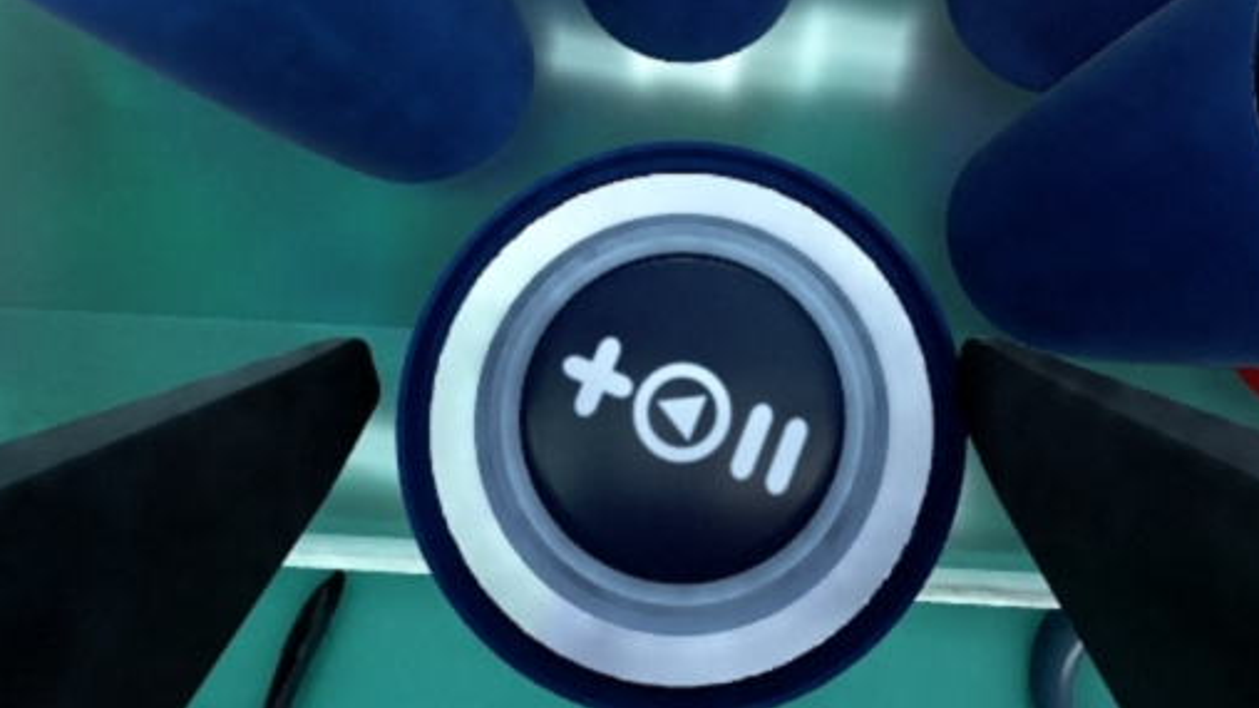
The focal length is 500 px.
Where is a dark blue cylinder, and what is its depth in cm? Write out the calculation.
Location: (681, 349)
Endpoints: (394, 432), (965, 432)
Span in pixels = 965 - 394 = 571 px
Actual span ≈ 8.6 cm
Distance from the camera = focal length × actual span / span in pixels = 500 × 8.6 / 571 = 7.5 cm
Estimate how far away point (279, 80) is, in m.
0.106
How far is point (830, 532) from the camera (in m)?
0.070
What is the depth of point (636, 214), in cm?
7.3
